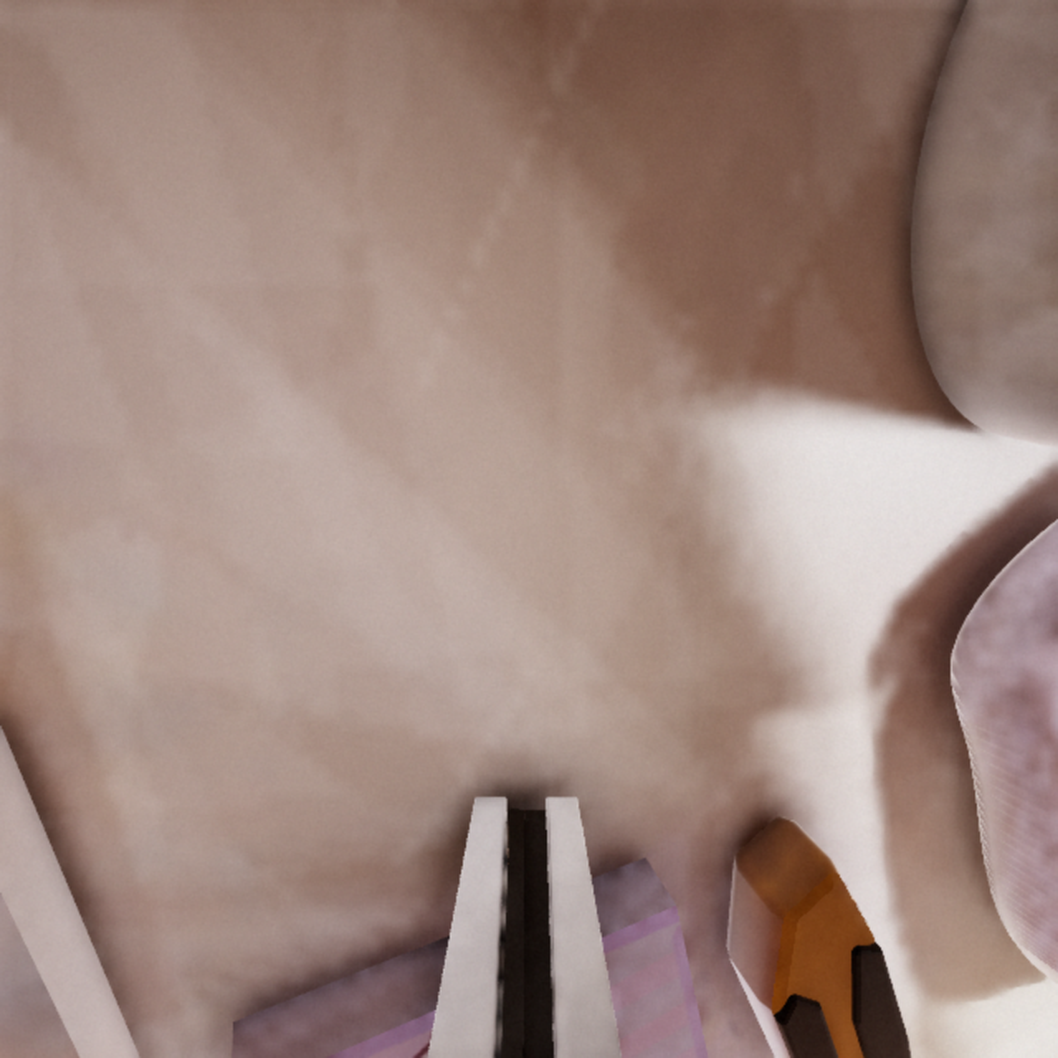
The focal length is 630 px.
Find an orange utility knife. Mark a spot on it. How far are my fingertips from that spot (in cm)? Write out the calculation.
Where the fingertips would meet: at (526, 864), depth ≈ 8.8 cm
Orange utility knife: at (791, 883), depth ≈ 10.2 cm
Ahead = object depth − fingertip depth = 10.2 − 8.8 = 1.4 cm
Right of the fingertips ≈ 4.3 cm
Down from the fingertips ≈ 1.1 cm
Total distance = √(ahead² + right² + down²) = √(1.4² + 4.3² + 1.1²) = 4.7 cm
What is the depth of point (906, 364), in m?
0.086
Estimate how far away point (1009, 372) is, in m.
0.078
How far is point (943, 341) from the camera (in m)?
0.082
